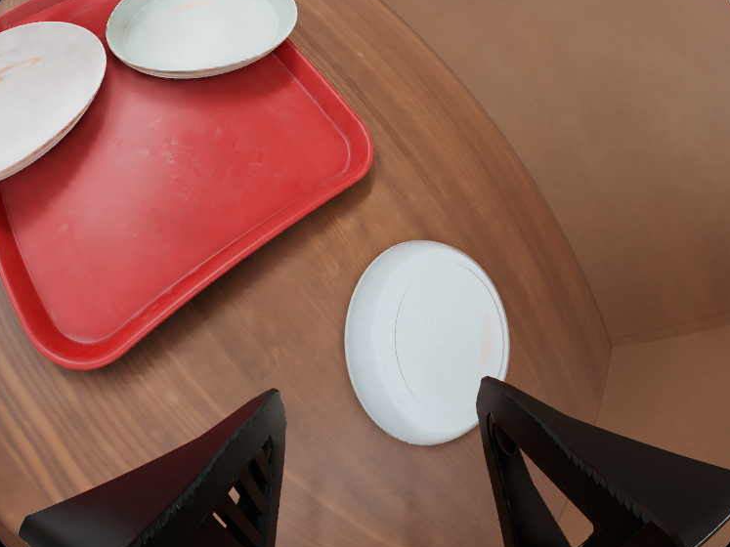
What depth would a depth sensor at the camera report for the plate at (417, 339)? Give it in centimetres. Leave out the unit.
22.9
Can you tell if pixel (226, 243) is more than 9 cm away from the camera? Return a boolean.
True
Give me the depth of pixel (57, 416). Give it in centimetres. Leave out the unit.
10.9
How far away from the viewer does pixel (230, 407) sit? Give it in centimetres. Leave out the unit.
17.1
Farther one, pixel (649, 351) or pixel (322, 448)?
pixel (649, 351)
